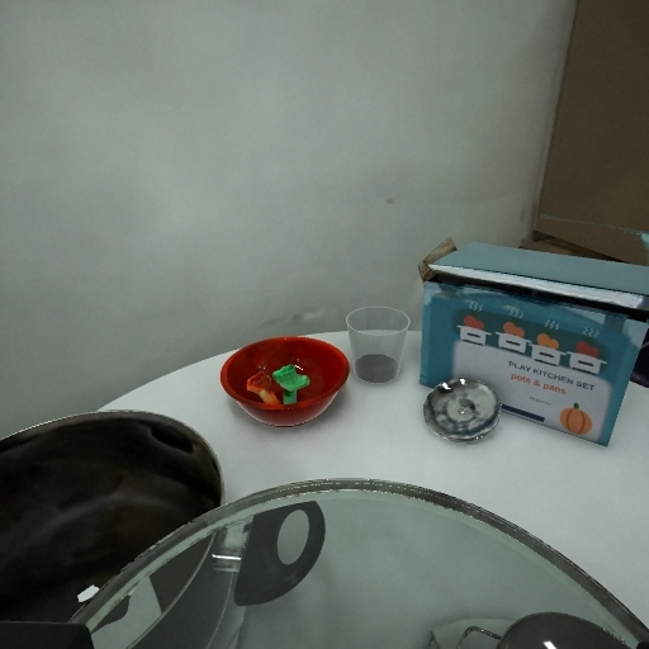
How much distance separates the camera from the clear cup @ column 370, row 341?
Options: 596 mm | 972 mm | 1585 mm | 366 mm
596 mm
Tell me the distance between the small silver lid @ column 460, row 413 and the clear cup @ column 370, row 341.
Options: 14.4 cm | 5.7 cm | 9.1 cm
14.4 cm
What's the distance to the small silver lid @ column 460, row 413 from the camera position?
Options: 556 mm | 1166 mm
556 mm
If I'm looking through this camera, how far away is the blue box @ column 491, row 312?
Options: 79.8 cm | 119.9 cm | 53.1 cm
53.1 cm
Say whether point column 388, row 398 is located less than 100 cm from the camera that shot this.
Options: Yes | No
Yes
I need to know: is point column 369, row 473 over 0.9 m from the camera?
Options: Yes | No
No
